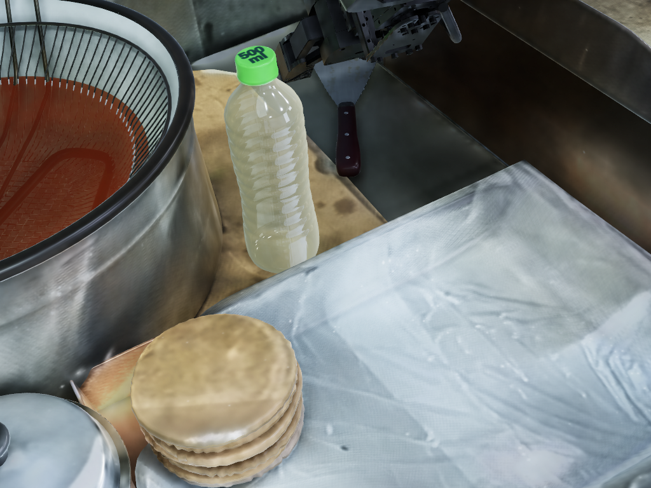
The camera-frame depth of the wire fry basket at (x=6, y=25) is 0.90 meters.
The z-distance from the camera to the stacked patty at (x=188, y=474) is 0.66 meters.
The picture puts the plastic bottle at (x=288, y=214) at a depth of 0.78 meters.
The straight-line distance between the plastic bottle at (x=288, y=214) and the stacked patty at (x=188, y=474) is 0.22 meters.
